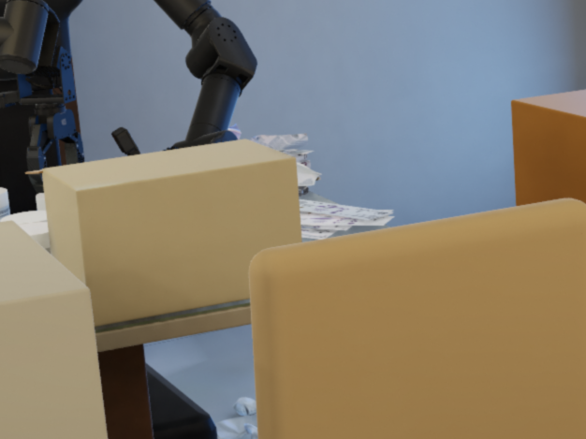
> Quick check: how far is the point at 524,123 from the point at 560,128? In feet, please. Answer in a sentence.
The actual distance between the point at 524,123 and the point at 560,128 is close to 0.4 feet.
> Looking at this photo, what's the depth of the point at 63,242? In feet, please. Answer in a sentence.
The point at 63,242 lies at roughly 8.4 feet from the camera.
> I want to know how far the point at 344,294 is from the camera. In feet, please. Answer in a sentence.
Relative to the camera, the point at 344,294 sits at a depth of 6.6 feet.
